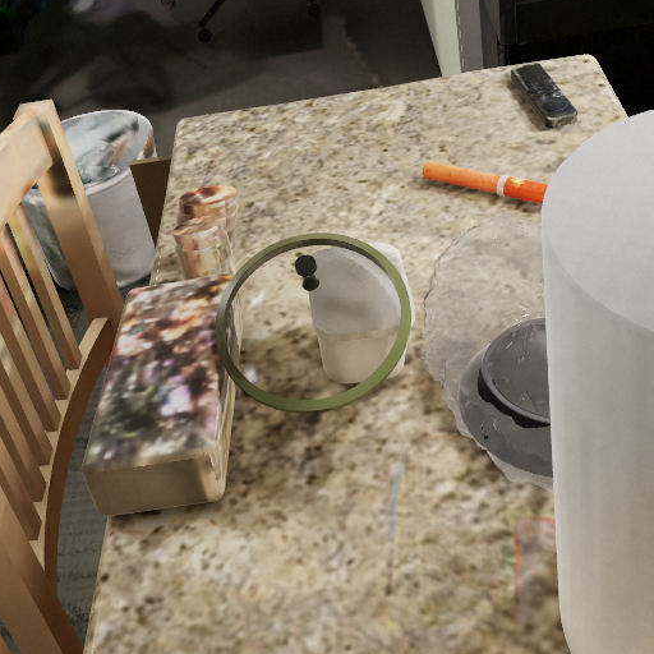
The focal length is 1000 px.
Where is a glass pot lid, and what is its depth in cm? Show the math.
Position in the image: (337, 302)
Opposite edges: (219, 354), (407, 291)
Size in pixels = sqrt((407 - 219)**2 + (354 - 291)**2) = 198 px
Actual size ~ 14.7 cm
Depth = focal length * actual size / size in pixels = 1000 * 14.7 / 198 = 74.2 cm
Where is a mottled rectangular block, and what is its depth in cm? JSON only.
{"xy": [184, 454], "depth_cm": 68.3}
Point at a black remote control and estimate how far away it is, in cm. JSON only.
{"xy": [539, 83], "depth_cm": 106.7}
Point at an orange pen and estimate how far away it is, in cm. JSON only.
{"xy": [434, 169], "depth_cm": 96.9}
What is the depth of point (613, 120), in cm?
100.5
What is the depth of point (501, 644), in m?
0.58
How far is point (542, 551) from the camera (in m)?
0.63
